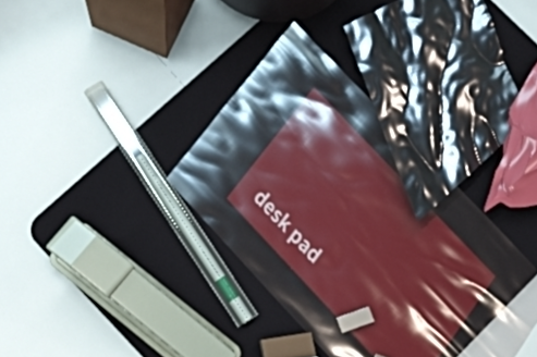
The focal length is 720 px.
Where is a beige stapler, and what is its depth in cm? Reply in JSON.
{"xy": [98, 277], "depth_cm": 47.4}
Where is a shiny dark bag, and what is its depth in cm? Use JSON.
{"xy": [447, 72], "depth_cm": 55.8}
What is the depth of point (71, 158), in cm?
55.1
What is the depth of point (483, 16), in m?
0.568
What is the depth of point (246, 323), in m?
0.535
